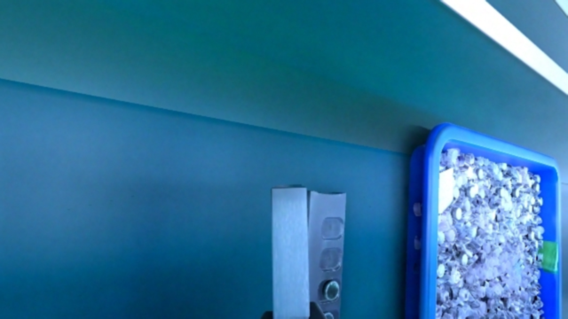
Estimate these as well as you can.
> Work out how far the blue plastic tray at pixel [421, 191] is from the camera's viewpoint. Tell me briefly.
It's about 27.7 cm away.
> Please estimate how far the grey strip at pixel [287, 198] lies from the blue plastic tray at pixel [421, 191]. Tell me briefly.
About 21.7 cm.
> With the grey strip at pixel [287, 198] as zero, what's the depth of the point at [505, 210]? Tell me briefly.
31.0 cm.
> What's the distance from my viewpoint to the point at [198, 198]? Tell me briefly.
17.6 cm from the camera.
